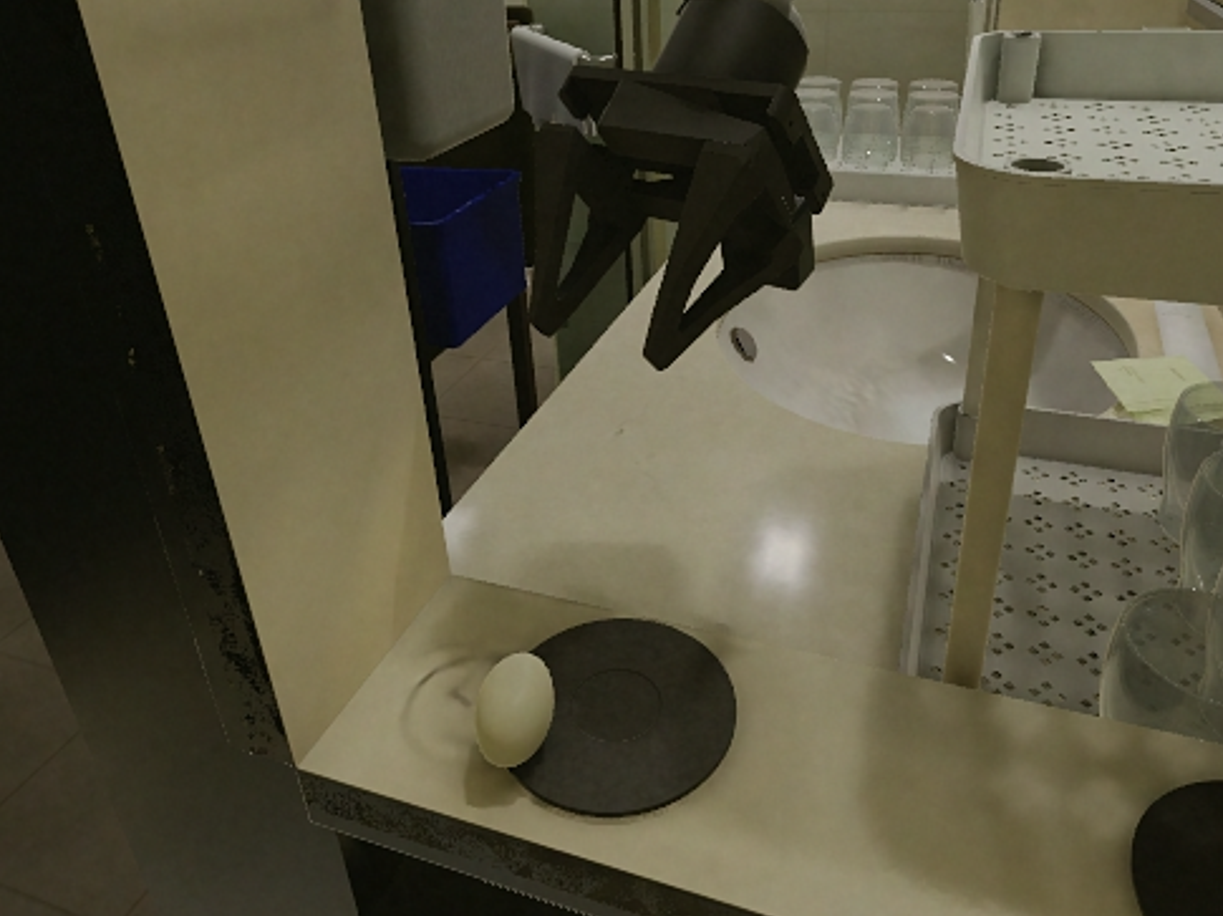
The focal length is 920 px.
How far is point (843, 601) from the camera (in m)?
0.509
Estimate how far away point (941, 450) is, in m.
0.627
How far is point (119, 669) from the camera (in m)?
0.362
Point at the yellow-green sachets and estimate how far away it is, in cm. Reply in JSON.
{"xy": [1143, 392], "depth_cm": 67.3}
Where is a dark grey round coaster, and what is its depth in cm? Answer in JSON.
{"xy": [664, 717], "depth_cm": 34.0}
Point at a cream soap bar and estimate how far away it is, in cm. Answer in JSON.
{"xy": [510, 687], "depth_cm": 32.1}
